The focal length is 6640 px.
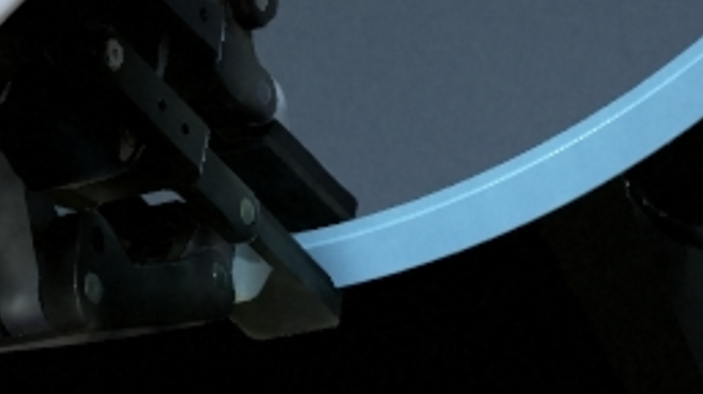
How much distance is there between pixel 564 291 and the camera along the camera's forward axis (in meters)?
1.581

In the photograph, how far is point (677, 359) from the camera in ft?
5.303

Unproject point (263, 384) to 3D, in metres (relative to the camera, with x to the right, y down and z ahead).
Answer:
(-0.020, 0.042, 1.494)

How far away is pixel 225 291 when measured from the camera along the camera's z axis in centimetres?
128.6

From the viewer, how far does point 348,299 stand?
1518 millimetres

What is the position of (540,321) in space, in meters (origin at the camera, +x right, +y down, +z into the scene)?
(0.045, 0.030, 1.574)

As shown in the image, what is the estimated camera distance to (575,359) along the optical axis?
1584 millimetres

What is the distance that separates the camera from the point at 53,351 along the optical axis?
1.455 metres

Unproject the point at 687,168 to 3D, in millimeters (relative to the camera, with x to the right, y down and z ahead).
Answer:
(70, -6, 1388)

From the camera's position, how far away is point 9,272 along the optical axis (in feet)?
4.093

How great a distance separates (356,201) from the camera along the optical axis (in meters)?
1.345

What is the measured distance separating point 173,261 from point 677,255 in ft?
0.467

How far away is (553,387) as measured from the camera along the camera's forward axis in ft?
5.176
